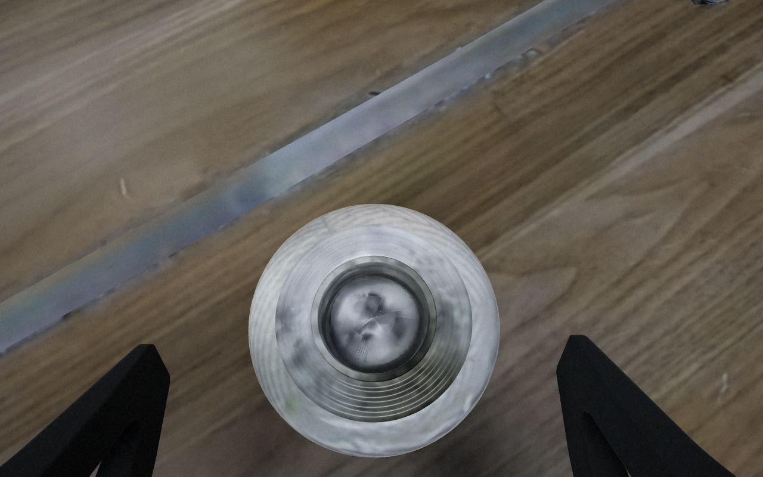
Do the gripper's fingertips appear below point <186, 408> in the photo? No
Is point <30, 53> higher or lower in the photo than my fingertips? Higher
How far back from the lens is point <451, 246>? 9.6 centimetres
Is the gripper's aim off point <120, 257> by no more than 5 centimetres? No
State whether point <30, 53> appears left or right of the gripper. Left
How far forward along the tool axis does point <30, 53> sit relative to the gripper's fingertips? 16.4 centimetres
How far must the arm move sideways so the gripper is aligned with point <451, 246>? Right: 1.8 centimetres
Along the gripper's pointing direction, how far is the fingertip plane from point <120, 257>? 7.9 centimetres
